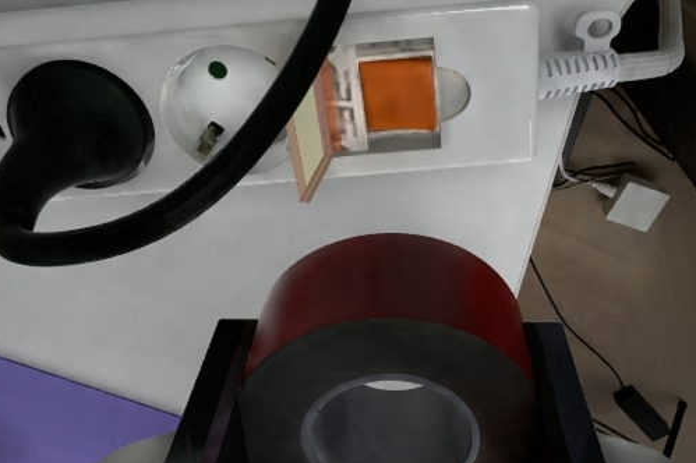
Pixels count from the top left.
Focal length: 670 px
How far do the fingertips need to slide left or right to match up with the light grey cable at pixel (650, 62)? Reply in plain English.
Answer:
The left-right offset of the light grey cable at pixel (650, 62) with respect to the end effector is 7.9 cm right.
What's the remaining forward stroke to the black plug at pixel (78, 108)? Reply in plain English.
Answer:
The black plug at pixel (78, 108) lies ahead of the gripper tips, along the gripper axis, by 6.4 cm.
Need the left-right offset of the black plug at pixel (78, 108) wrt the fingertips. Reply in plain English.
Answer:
Measured sideways from the fingers, the position of the black plug at pixel (78, 108) is 8.2 cm left.
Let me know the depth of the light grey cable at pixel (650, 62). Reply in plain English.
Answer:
The light grey cable at pixel (650, 62) sits 21.1 cm from the camera.
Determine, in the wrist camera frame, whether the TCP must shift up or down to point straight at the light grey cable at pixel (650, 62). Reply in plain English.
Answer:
To be aimed dead at the light grey cable at pixel (650, 62), I should move in my camera view up.
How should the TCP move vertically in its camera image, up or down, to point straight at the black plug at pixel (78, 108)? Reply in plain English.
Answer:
To line up on the black plug at pixel (78, 108), the camera view shows the gripper should go up.
